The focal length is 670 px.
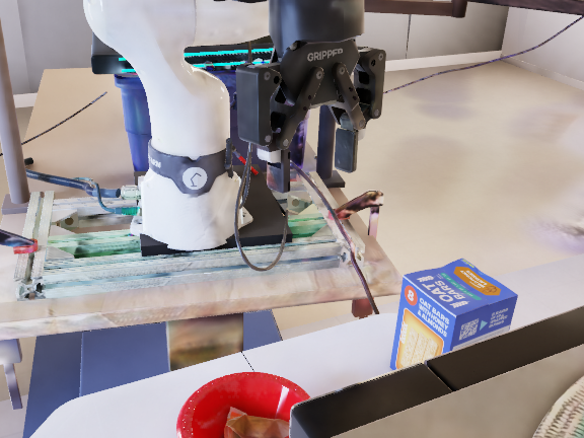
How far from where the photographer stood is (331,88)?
53.9 centimetres

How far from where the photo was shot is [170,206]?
3.121 ft

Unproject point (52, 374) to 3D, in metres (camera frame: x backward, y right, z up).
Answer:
(-1.649, -0.592, -0.384)

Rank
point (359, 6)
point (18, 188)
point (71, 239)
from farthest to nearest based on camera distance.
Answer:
1. point (18, 188)
2. point (71, 239)
3. point (359, 6)

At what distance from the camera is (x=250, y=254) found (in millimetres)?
984

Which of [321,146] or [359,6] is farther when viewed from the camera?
[321,146]

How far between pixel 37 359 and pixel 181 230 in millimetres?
948

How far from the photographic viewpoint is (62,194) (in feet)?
3.999

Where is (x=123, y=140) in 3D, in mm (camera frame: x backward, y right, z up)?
(-1456, -367, 171)

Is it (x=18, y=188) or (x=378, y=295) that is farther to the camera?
(x=18, y=188)

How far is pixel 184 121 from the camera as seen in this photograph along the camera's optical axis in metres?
0.890

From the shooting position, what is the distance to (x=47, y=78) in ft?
6.011

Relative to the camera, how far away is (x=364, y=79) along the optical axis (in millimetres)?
588

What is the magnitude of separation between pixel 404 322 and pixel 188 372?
268 mm

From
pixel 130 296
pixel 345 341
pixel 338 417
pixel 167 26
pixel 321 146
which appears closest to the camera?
pixel 338 417

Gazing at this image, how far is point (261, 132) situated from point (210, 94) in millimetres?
411

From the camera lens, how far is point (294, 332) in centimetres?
208.7

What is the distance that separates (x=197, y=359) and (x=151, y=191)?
26.1cm

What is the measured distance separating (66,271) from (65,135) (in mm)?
628

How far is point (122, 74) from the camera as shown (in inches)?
46.27

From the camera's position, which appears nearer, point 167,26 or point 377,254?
point 167,26

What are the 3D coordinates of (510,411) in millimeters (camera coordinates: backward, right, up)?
(-356, 115, -101)

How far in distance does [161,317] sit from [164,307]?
0.057 feet
